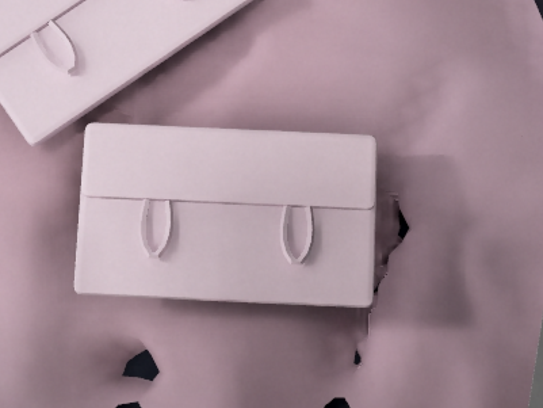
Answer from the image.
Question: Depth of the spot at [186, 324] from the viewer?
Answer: Estimated at 4.6 in.

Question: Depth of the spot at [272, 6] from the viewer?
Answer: Estimated at 4.6 in.

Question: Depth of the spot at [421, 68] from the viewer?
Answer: Estimated at 4.7 in.

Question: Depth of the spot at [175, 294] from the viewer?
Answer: Estimated at 4.2 in.

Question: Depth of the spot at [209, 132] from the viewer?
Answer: Estimated at 4.3 in.

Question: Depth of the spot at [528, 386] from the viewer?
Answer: Estimated at 4.7 in.

